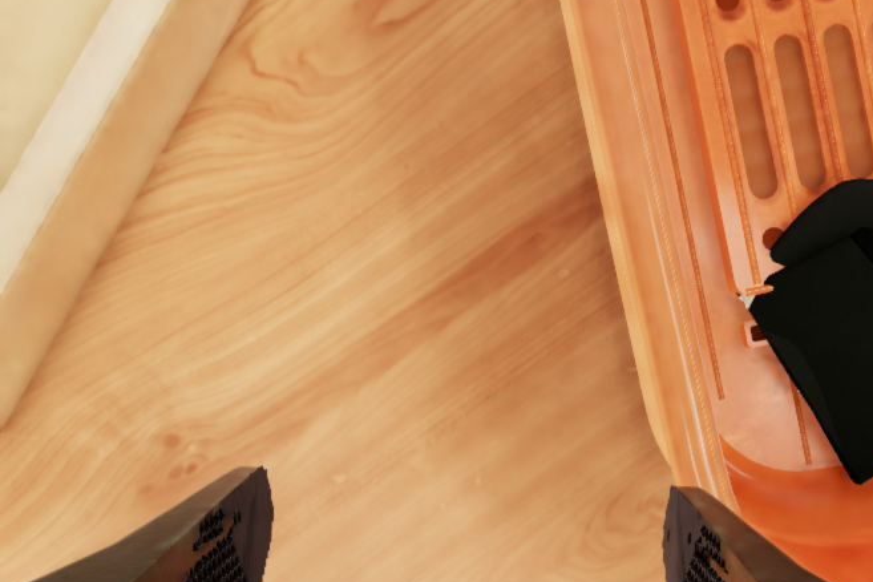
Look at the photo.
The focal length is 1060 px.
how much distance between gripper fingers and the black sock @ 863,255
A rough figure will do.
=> 0.23 m, roughly.
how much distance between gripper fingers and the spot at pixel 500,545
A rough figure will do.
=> 0.23 m, roughly.
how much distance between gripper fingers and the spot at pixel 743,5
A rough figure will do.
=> 0.26 m, roughly.
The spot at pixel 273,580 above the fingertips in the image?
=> No.
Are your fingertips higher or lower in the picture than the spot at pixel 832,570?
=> The fingertips are higher in the picture.
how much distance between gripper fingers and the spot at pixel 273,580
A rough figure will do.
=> 0.24 m, roughly.
